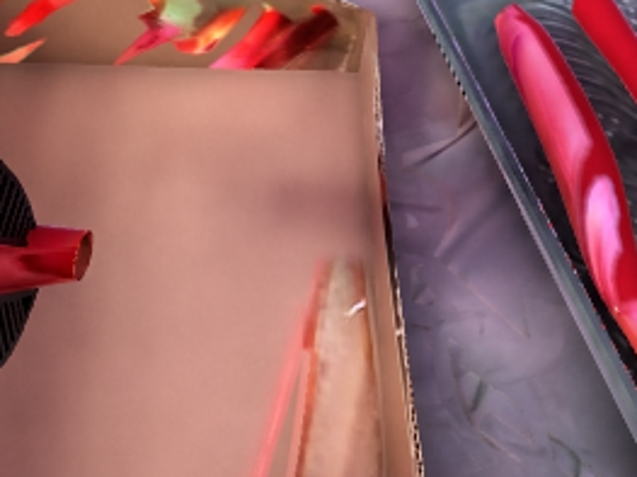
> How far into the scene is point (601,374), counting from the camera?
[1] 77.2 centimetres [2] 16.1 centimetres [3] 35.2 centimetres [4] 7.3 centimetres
[3] 35.2 centimetres
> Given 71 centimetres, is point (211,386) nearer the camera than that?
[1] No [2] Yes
[2] Yes
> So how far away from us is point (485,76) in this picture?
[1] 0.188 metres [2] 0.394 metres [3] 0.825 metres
[2] 0.394 metres
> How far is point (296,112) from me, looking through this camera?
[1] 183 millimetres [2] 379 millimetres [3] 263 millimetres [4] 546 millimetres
[2] 379 millimetres
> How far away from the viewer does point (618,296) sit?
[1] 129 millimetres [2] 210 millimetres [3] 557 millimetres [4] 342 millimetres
[4] 342 millimetres
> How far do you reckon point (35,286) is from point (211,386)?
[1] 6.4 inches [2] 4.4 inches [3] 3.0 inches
[1] 6.4 inches
